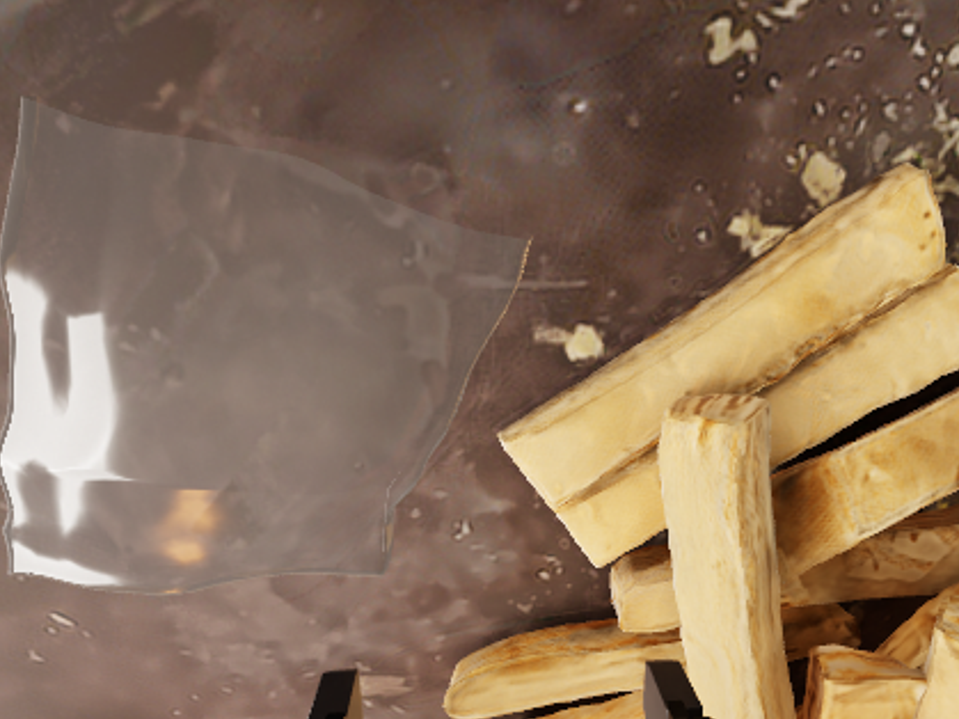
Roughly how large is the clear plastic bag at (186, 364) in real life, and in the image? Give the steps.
True span ≈ 14.5 cm
Edge pixels: (9, 331), (455, 415)
Span in pixels = √((455 - 9)² + (415 - 331)²) = 454 px
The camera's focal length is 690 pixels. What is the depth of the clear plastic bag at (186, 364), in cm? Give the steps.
Depth = focal length · true span / span in pixels = 690 · 14.5 / 454 = 22.0 cm
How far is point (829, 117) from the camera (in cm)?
25.1
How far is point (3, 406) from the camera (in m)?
0.27
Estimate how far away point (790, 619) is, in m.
0.30
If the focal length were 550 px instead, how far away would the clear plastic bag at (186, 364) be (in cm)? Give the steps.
Depth = focal length · true span / span in pixels = 550 · 14.5 / 454 = 17.6 cm
